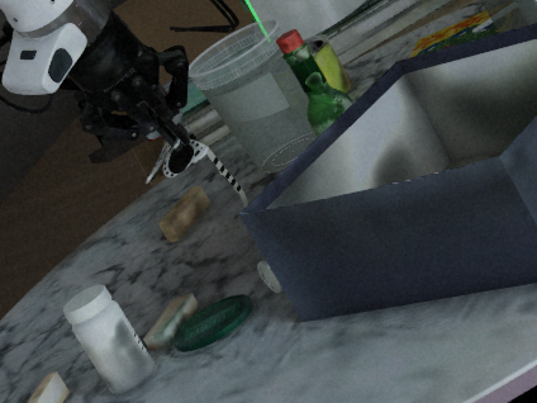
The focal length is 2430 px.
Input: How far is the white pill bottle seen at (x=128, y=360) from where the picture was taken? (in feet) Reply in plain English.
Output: It's about 7.4 ft away.
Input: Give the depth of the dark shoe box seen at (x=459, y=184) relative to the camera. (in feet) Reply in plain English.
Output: It's 6.4 ft away.
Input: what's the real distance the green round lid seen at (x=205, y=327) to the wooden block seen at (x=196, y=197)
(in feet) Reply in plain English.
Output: Looks like 1.2 ft.
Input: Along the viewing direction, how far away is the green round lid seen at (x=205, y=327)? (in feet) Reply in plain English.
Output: Maybe 7.5 ft.
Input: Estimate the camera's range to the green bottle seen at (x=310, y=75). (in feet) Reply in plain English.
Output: The depth is 7.8 ft.
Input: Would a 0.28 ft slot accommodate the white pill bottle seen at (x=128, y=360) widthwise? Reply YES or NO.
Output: YES
